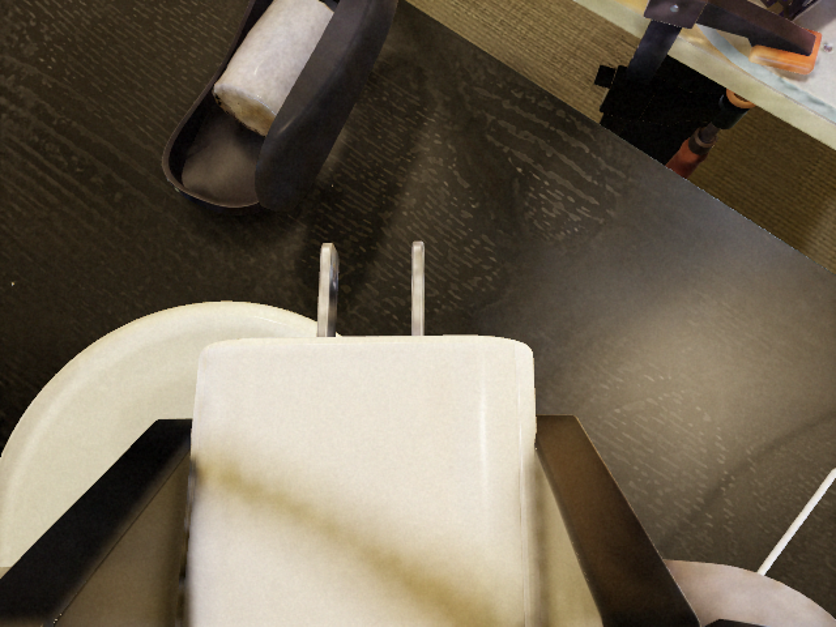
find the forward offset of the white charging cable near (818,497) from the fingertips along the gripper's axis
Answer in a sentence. Moving straight along its axis, the tool tip reaches the level of the white charging cable near (818,497) after 171 mm.
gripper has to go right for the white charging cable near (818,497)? yes
